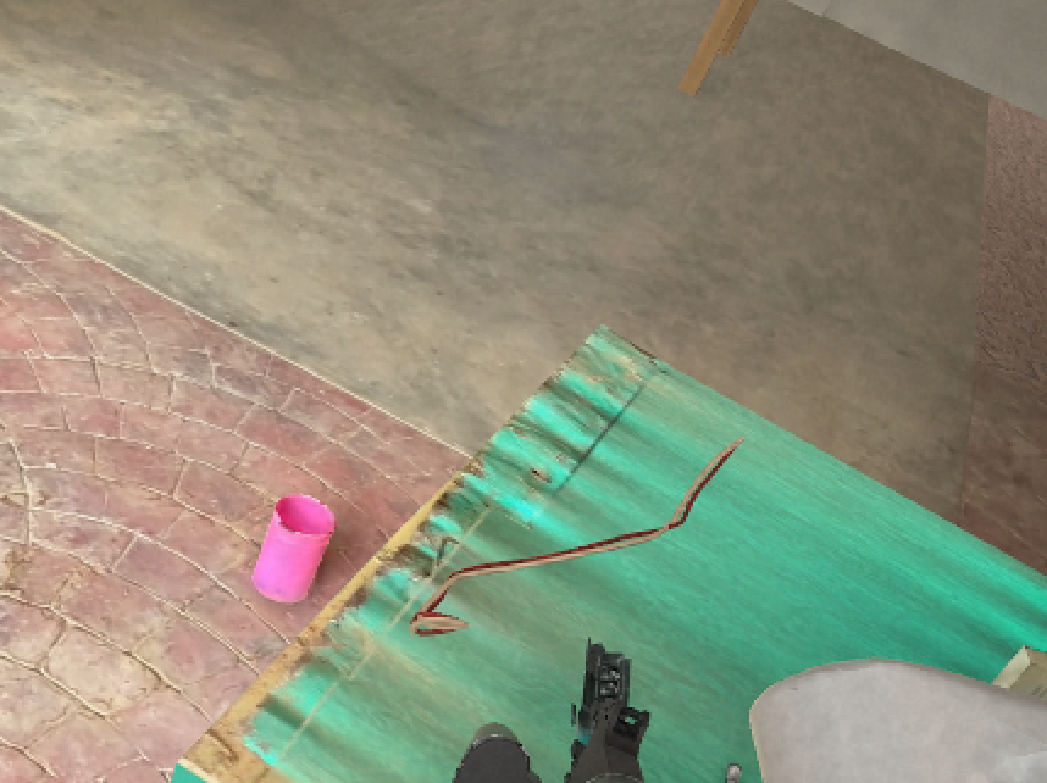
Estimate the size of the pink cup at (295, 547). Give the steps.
Actual span ≈ 17.7 cm
Opposite edges: (277, 602), (312, 497)
Span in pixels = √((312 − 277)² + (602 − 497)²) = 111 px
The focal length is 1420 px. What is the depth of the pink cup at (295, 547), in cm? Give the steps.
Distance = focal length × actual span ÷ span in pixels = 1420 × 17.7 ÷ 111 = 226.4 cm
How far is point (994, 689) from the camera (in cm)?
46.2
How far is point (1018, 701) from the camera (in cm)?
45.7
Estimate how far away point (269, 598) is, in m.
2.299
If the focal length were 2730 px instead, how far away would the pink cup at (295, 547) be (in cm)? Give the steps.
Distance = focal length × actual span ÷ span in pixels = 2730 × 17.7 ÷ 111 = 435.3 cm
